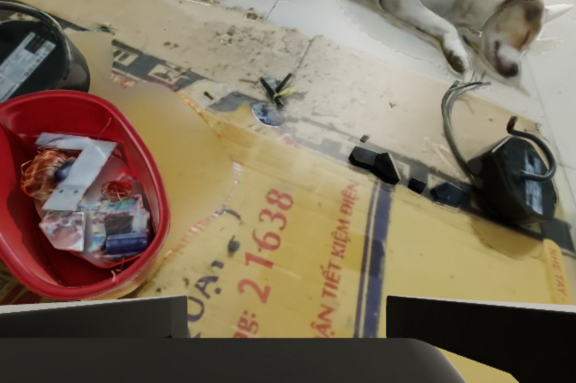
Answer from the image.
(1) What distance is the black round housing at (x=18, y=54) from the robot's fingertips? Answer in centimeters.
Solution: Approximately 41.9 centimeters.
(2) How would you describe where the spot at (x=317, y=334) is, relative to the fingers, on all three gripper axes? Answer in centimeters.
Solution: 3.2 centimeters to the right, 12.4 centimeters down, 21.9 centimeters forward.
(3) Give the distance from the end effector fingertips to the capacitor. Answer in centimeters.
Solution: Approximately 24.8 centimeters.
(4) The spot at (x=0, y=264) — how far ahead of the fingertips along the approach axis? Answer in centimeters.
Solution: Approximately 19.6 centimeters.
(5) gripper to the spot at (x=0, y=264): go left or go right?
Solution: Left.
